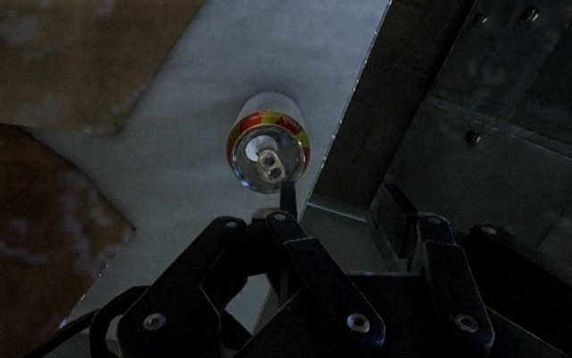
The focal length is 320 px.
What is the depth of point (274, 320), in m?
0.082
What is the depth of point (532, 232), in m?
0.519
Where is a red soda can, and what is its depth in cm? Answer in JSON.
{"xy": [277, 147], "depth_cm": 23.5}
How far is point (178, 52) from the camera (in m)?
0.320
